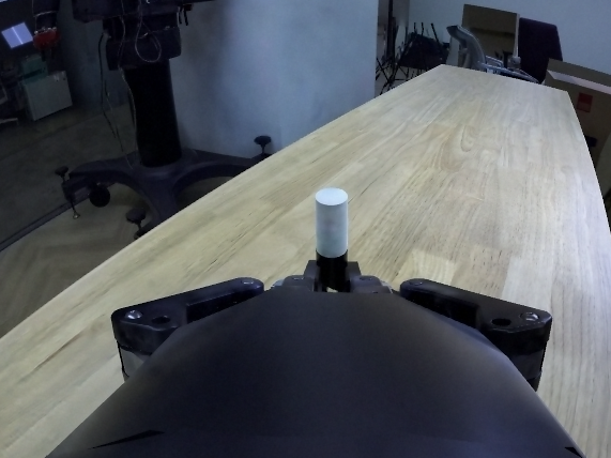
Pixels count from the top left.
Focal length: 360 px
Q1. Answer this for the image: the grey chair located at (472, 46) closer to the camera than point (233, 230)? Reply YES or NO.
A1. NO

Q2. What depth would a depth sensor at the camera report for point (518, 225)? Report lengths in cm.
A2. 38.1

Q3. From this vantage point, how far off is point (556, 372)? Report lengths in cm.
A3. 22.1

